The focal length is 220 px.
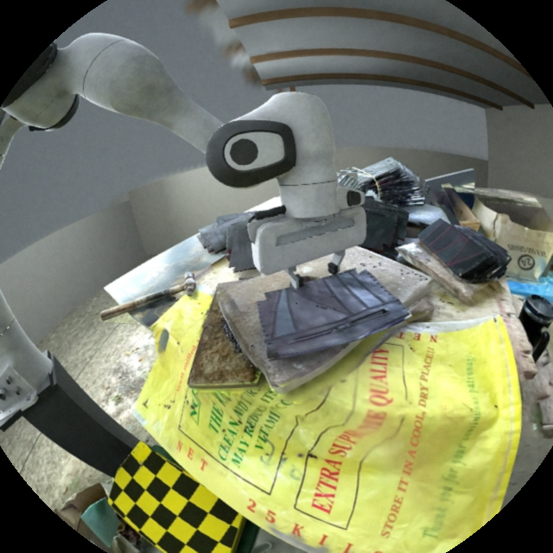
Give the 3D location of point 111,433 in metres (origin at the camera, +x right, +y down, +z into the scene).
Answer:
(-0.432, 0.412, 0.369)

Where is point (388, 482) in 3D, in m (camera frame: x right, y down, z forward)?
(0.123, 0.227, 0.148)

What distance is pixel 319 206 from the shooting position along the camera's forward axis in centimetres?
28.1

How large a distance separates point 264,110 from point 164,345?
0.426 metres

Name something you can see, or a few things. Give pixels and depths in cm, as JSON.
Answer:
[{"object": "flat rectangular slab", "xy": [215, 356], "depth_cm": 30.9}]

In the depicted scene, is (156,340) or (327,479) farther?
(156,340)

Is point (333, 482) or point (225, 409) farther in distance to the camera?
point (225, 409)

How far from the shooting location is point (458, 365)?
0.221 m

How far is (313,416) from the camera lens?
8.90 inches

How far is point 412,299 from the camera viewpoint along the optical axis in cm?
33.4

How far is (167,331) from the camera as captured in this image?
0.394 metres

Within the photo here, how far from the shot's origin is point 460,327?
26.1 cm

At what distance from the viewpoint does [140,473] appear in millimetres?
291

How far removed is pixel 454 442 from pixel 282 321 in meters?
0.280

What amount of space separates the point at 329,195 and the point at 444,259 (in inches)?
13.26

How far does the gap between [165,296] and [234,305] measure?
208 mm

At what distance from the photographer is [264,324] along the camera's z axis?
301 mm
